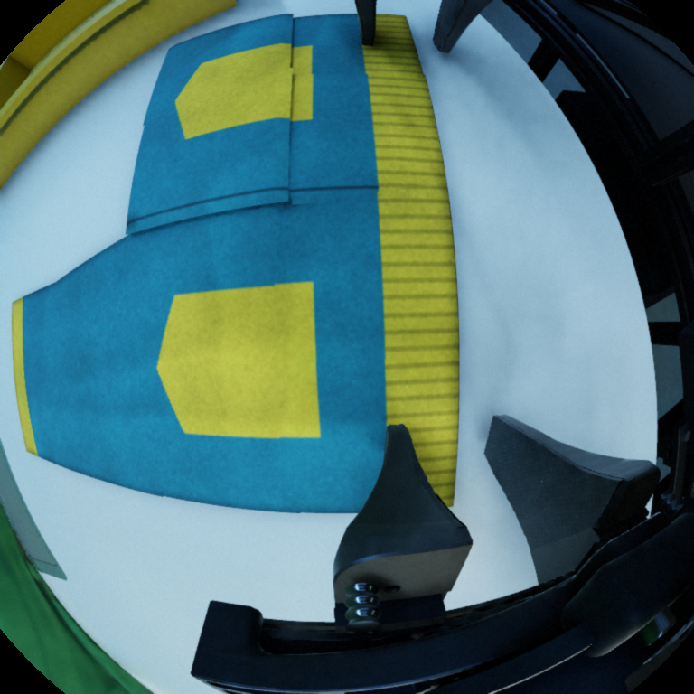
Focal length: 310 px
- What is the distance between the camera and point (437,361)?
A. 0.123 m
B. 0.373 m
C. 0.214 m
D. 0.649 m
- A
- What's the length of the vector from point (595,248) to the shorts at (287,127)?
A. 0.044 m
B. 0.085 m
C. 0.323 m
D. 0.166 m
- D
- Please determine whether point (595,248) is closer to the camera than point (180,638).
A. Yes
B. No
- A
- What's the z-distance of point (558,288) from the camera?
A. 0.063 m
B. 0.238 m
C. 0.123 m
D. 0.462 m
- C
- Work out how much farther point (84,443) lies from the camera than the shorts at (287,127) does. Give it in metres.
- 0.022 m
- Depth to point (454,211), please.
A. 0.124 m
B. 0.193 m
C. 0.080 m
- A
